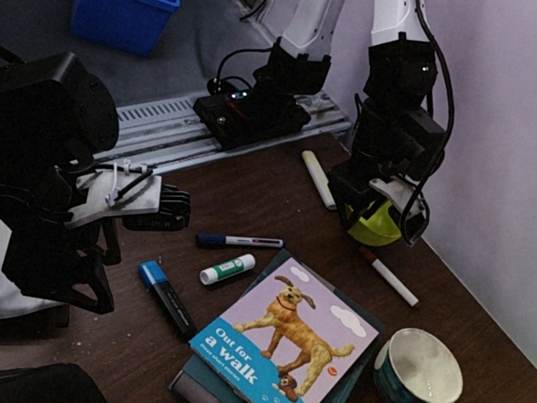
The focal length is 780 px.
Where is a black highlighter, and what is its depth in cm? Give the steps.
Position in the image: (178, 324)
Edge pixels: (157, 283), (189, 335)
Apparent size = sqrt((189 - 157)^2 + (335 - 283)^2) = 61 px
Real size: about 7.4 cm
Depth = focal length * real size / apparent size = 780 * 7.4 / 61 = 94.6 cm
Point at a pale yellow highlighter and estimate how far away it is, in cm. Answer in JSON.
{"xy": [314, 166], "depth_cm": 125.9}
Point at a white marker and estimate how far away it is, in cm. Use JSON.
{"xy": [253, 241], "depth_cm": 108.5}
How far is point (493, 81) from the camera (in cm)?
121.7
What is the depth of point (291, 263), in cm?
104.6
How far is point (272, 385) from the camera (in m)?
0.885
